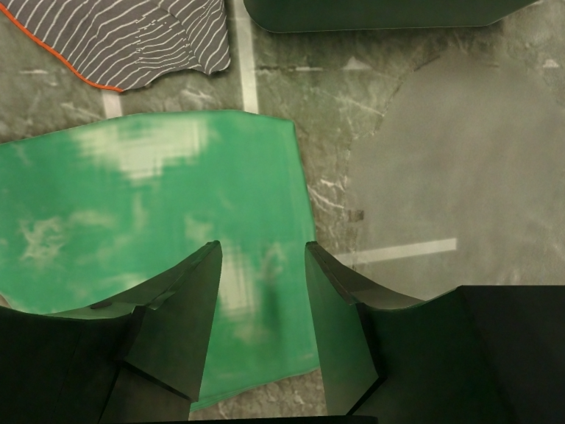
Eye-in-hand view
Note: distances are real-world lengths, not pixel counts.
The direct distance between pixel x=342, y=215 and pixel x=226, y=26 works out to 6.8 in.
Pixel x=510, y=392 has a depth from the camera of 1.0 in.
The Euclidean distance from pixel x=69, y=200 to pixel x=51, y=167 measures 1.0 in.
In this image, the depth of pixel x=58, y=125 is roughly 8.2 in.
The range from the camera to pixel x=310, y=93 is 9.4 in.
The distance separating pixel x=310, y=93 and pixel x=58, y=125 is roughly 7.4 in.
